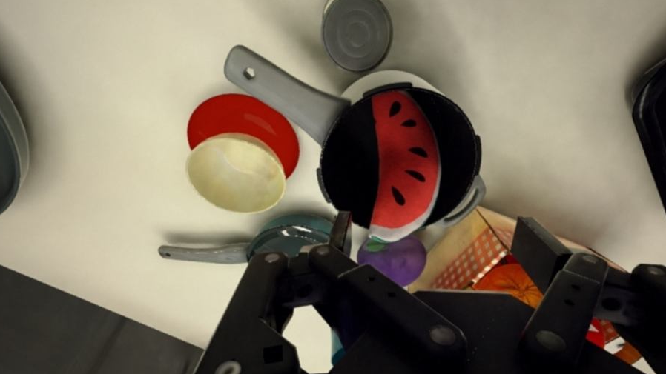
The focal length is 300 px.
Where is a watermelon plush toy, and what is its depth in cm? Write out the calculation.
Location: (406, 182)
Opposite edges: (379, 166), (441, 167)
Span in pixels = √((441 - 379)² + (167 - 166)²) = 62 px
Actual span ≈ 4.8 cm
Depth = focal length · actual span / span in pixels = 300 · 4.8 / 62 = 23.2 cm
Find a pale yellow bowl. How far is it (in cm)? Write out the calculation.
Location: (231, 162)
Opposite edges: (204, 141), (271, 208)
Span in pixels = √((271 - 204)² + (208 - 141)²) = 95 px
Actual span ≈ 8.2 cm
Depth = focal length · actual span / span in pixels = 300 · 8.2 / 95 = 25.9 cm
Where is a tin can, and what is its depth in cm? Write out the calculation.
Location: (351, 40)
Opposite edges: (321, 30), (392, 30)
Span in pixels = 392 - 321 = 71 px
Actual span ≈ 4.3 cm
Depth = focal length · actual span / span in pixels = 300 · 4.3 / 71 = 18.2 cm
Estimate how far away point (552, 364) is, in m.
0.07
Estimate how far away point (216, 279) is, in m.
0.40
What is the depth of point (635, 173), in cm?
34.4
